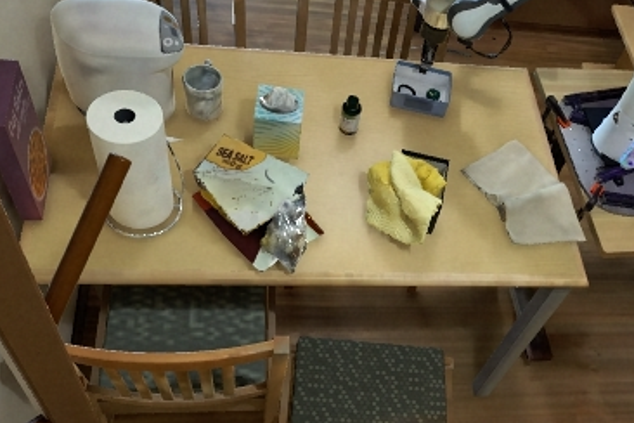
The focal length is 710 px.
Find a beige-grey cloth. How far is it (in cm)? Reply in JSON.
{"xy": [527, 182], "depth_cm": 186.7}
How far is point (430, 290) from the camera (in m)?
2.569
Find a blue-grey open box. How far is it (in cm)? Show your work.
Location: (418, 101)
Edge pixels: (393, 82), (450, 95)
Span in pixels = sqrt((450 - 393)^2 + (95 - 82)^2) = 58 px
True span: about 16.2 cm
Depth = focal length * true span / span in pixels = 710 * 16.2 / 58 = 198.3 cm
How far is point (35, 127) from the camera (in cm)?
151.3
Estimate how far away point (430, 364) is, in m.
1.904
